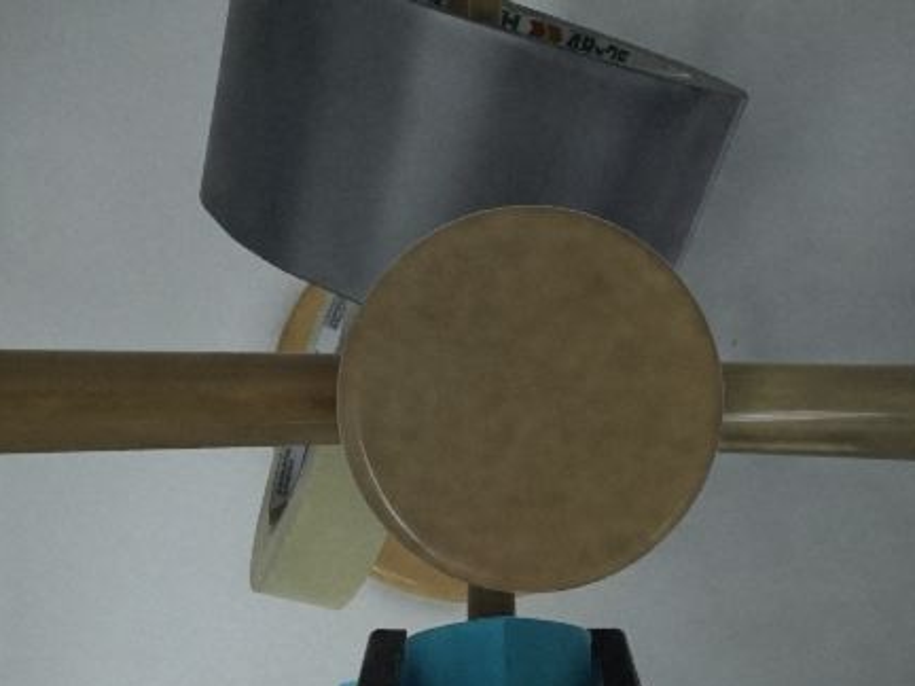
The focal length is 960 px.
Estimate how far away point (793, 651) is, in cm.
41.0
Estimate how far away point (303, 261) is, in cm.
16.6
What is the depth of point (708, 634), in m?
0.408
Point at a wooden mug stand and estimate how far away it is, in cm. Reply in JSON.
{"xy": [532, 352], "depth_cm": 5.5}
